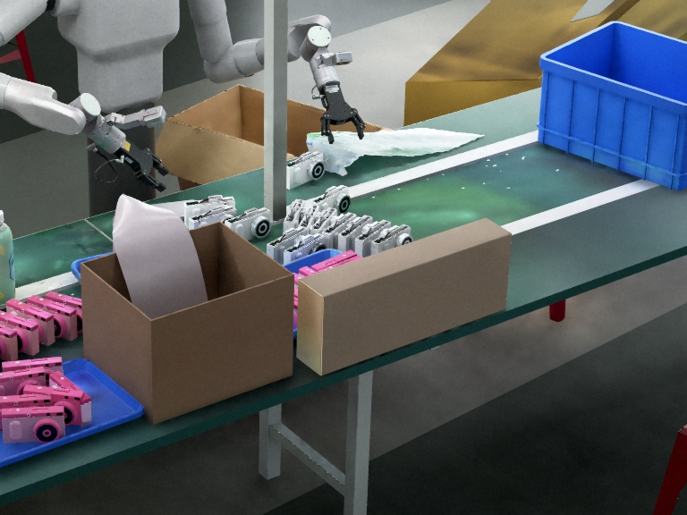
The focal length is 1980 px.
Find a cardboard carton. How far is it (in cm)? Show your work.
Location: (193, 372)
Edges: (84, 353), (294, 290)
Size in pixels = sqrt((294 - 84)^2 + (353 - 290)^2) = 219 px
Actual size ≈ 45.2 cm
Depth = focal length * actual size / size in pixels = 1980 * 45.2 / 219 = 408.7 cm
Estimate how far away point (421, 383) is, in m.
5.390
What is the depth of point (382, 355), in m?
4.098
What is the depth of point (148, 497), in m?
4.885
